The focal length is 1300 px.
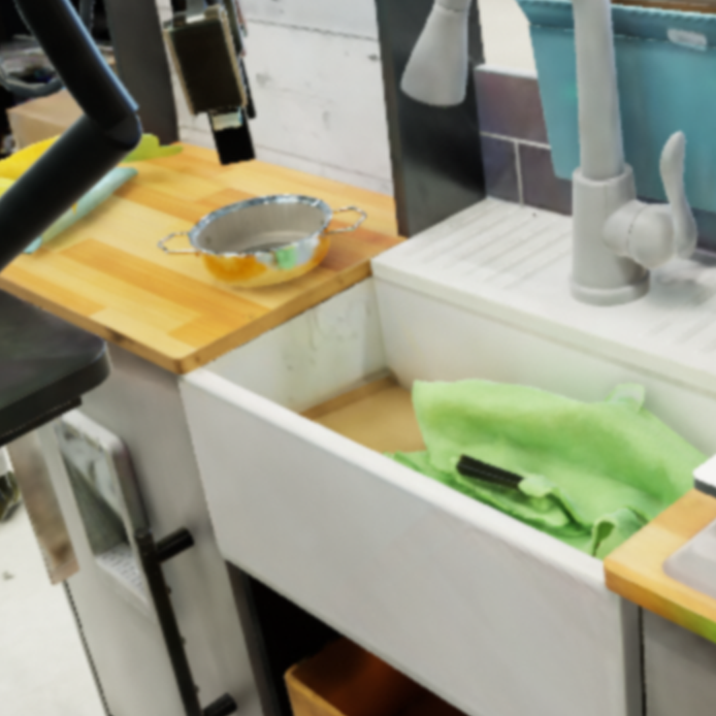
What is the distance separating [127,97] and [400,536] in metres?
0.456

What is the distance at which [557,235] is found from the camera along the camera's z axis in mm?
870

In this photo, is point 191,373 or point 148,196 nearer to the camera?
point 191,373

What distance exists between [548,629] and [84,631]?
71.2cm

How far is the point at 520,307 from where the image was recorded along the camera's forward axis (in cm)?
78.7

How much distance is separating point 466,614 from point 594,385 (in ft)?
0.572

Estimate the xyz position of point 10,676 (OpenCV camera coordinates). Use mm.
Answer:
(-388, 355, 1435)

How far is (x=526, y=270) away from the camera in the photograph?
830 mm

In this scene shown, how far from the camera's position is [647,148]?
30.18 inches

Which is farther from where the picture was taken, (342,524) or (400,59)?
(400,59)

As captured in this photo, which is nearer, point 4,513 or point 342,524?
point 342,524

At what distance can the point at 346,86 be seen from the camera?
0.961 metres

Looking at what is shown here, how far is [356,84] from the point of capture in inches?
37.46

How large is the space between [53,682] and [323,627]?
579 millimetres

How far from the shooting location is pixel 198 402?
800mm

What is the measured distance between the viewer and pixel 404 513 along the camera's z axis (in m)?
0.674

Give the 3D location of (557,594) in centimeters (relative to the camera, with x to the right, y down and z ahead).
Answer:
(9.3, 11.0, 60.3)
